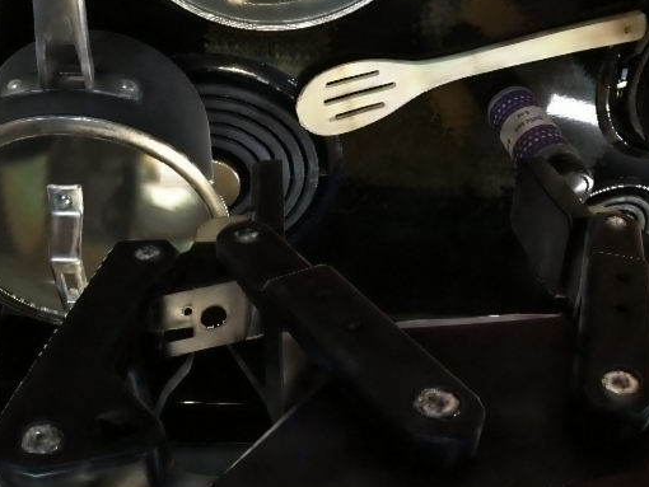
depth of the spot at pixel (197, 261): 12 centimetres.
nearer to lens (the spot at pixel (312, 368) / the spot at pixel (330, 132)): The spot at pixel (312, 368).
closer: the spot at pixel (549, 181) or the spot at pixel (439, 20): The spot at pixel (549, 181).
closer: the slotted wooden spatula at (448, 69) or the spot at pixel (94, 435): The spot at pixel (94, 435).
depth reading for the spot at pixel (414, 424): 7 centimetres.
